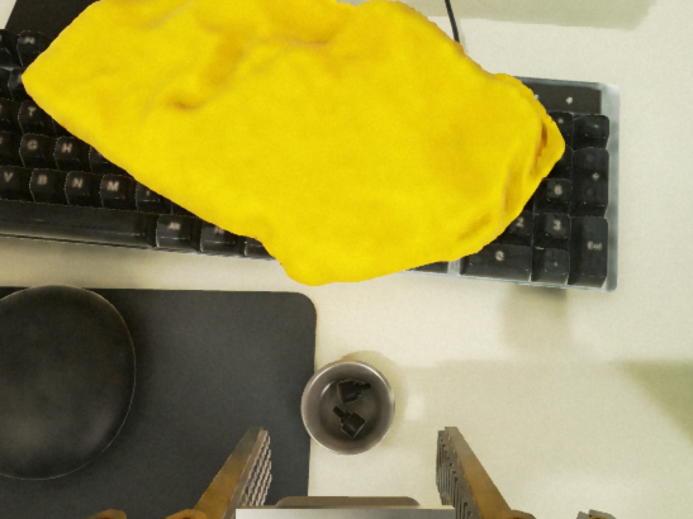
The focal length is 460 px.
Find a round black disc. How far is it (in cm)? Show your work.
Pixel: (20, 365)
Edge pixels: (42, 285), (42, 479)
Size in pixels = 479 - 285 = 194 px
Actual size ≈ 9.2 cm
Depth = focal length · actual size / size in pixels = 460 · 9.2 / 194 = 21.8 cm
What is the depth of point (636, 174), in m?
0.276
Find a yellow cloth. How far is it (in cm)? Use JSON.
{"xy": [259, 106], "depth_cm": 21.9}
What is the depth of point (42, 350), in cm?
21.1
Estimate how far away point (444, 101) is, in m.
0.217
